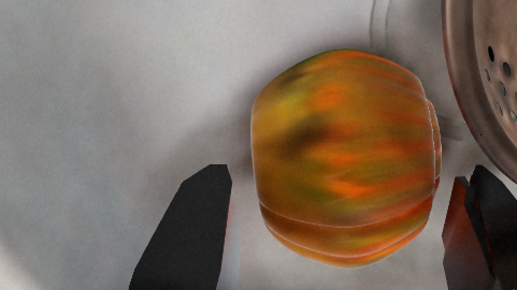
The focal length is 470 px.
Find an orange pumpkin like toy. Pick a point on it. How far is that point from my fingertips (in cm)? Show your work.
Where the fingertips would meet: pixel (343, 204), depth ≈ 11.4 cm
Orange pumpkin like toy: pixel (382, 145), depth ≈ 9.7 cm
Ahead = object depth - fingertip depth = 9.7 - 11.4 = -1.7 cm
Right of the fingertips ≈ 0.6 cm
Down from the fingertips ≈ -1.4 cm
Straight-line distance = √(ahead² + right² + down²) = √((-1.7)² + 0.6² + (-1.4)²) = 2.3 cm
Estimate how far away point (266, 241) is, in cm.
15.1
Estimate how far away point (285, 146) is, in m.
0.102
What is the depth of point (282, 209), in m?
0.106
